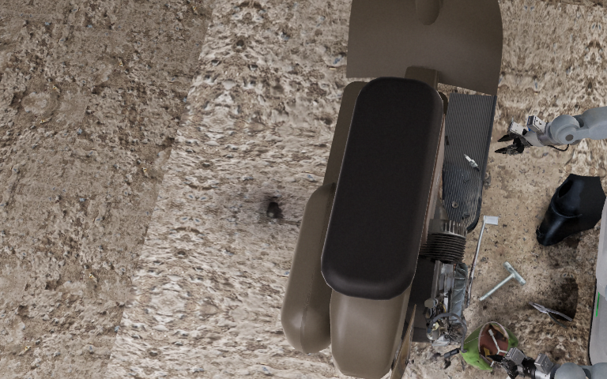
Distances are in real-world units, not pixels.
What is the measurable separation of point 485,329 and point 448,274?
0.425 meters

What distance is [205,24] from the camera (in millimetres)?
5038

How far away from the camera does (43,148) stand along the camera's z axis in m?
4.811

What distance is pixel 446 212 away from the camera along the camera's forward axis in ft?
13.679

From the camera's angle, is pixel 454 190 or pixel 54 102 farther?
pixel 54 102

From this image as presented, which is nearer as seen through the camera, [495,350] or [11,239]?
[495,350]

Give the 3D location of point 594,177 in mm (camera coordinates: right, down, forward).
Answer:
(1084, -46, 4454)

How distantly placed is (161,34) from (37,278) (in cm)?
118.3

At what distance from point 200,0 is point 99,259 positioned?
1254mm

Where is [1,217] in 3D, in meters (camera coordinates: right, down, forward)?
(-1.178, 0.110, 4.674)

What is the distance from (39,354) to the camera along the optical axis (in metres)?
4.383

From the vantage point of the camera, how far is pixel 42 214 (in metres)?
4.665

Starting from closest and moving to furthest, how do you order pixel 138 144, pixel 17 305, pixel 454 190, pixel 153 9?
pixel 454 190 → pixel 17 305 → pixel 138 144 → pixel 153 9

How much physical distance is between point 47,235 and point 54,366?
54.3 centimetres

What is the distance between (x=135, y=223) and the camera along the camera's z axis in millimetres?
4611

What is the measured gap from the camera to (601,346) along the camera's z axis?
395.9 cm

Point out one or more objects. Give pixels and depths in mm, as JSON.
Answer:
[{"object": "needle nose pliers", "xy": [544, 308], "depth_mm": 4277}, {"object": "long metal bar", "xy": [485, 221], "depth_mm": 4107}, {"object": "black plastic cover", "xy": [582, 201], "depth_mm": 4356}, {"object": "grey finned fan wheel", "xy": [457, 295], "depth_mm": 3866}]

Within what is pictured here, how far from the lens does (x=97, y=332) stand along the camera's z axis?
4404 mm
